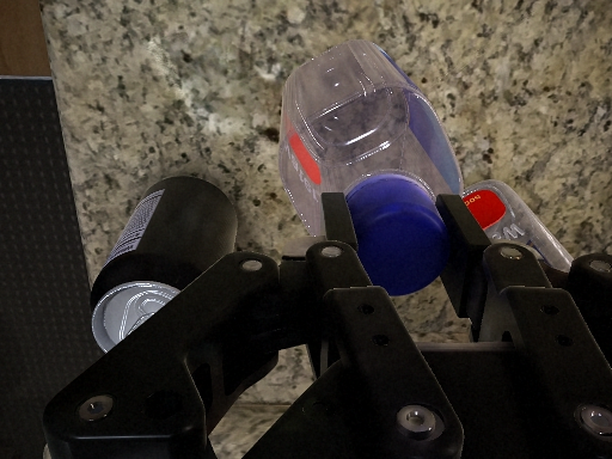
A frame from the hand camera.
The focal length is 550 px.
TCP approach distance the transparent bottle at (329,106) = 3.6cm
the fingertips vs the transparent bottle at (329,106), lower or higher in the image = Lower
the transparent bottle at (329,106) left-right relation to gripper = Left
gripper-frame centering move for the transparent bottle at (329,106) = 1.6cm to the left, then 2.7cm up
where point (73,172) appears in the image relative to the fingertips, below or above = Above
